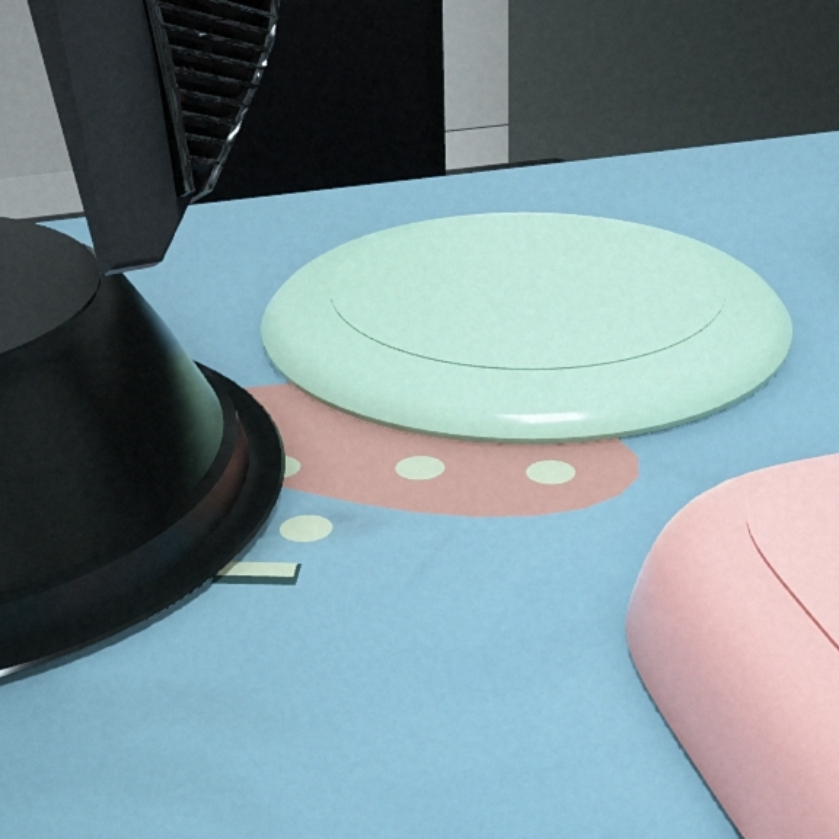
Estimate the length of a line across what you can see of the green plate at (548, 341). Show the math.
Actual size ≈ 13.4 cm
Edge pixels: (261, 328), (792, 328)
Size in pixels = 792 - 261 = 531 px
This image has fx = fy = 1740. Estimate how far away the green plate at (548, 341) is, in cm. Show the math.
Distance from the camera = focal length · actual size / size in pixels = 1740 · 13.4 / 531 = 43.9 cm
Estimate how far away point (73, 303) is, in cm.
34.8
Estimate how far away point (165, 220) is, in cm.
29.4
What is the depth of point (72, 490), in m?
0.329
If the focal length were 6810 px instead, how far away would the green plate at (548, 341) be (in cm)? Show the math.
Distance from the camera = focal length · actual size / size in pixels = 6810 · 13.4 / 531 = 171.9 cm
